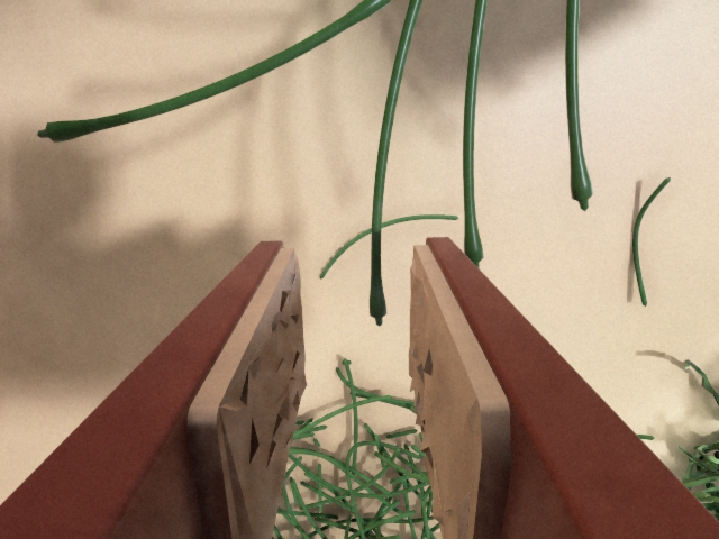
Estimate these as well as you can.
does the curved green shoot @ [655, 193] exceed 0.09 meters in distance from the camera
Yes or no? Yes
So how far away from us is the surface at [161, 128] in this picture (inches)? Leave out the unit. 6.2
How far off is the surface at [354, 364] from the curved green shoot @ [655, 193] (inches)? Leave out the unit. 5.1
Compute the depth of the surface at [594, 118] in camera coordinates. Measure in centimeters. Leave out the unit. 15.6
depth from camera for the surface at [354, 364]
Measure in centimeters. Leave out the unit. 18.9
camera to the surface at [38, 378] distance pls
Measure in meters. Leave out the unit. 0.190
